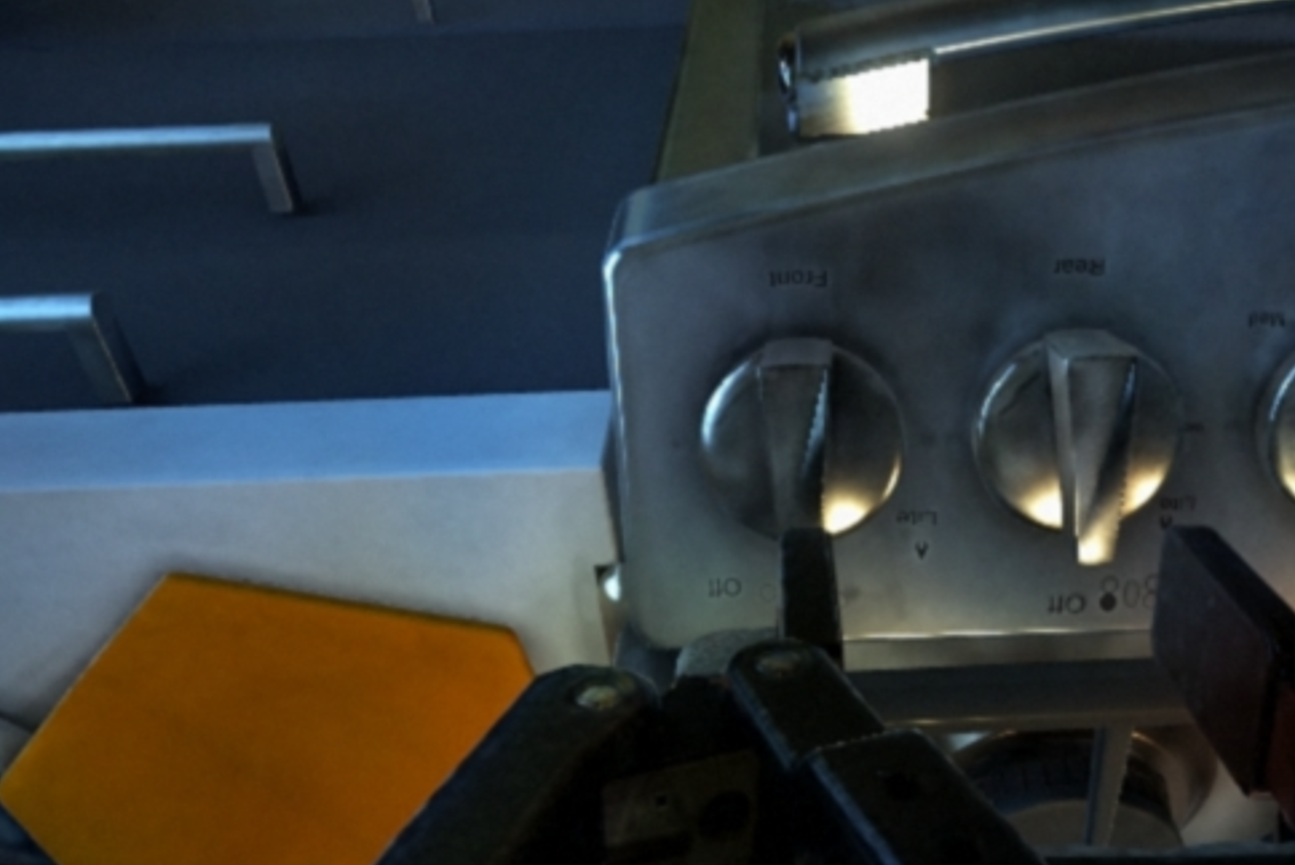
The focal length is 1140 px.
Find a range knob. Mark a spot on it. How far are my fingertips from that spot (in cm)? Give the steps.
Where the fingertips would meet: pixel (986, 579), depth ≈ 17.1 cm
Range knob: pixel (804, 427), depth ≈ 25.8 cm
Ahead = object depth - fingertip depth = 25.8 - 17.1 = 8.7 cm
Right of the fingertips ≈ -2.7 cm
Down from the fingertips ≈ -2.6 cm
Total distance = sqrt(ahead^2 + right^2 + down^2) = sqrt(8.7^2 + (-2.7)^2 + (-2.6)^2) = 9.5 cm
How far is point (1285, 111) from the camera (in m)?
0.272
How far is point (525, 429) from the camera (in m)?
0.335
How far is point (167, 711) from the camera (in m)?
0.368
